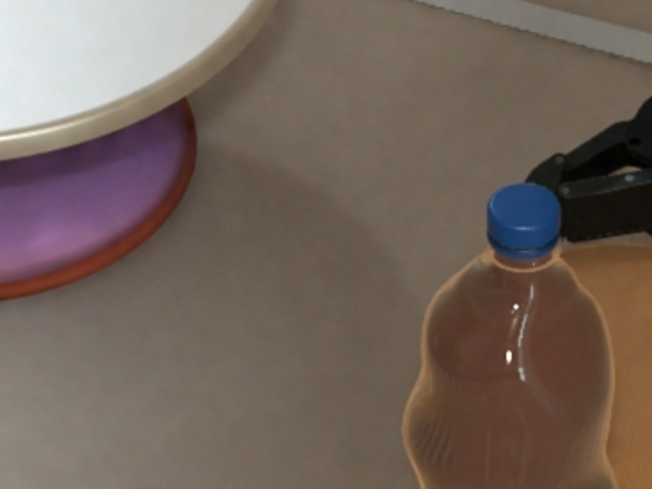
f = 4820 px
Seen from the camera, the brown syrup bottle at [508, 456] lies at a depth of 1.84 m.
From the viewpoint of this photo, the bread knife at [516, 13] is 2.35 m away.
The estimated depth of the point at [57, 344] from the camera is 2.17 m.
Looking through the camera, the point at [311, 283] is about 2.20 m away.
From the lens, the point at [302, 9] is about 2.36 m away.
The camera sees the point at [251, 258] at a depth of 2.21 m.
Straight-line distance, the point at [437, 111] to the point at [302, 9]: 0.10 m.
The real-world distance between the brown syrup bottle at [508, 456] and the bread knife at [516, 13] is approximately 0.54 m.
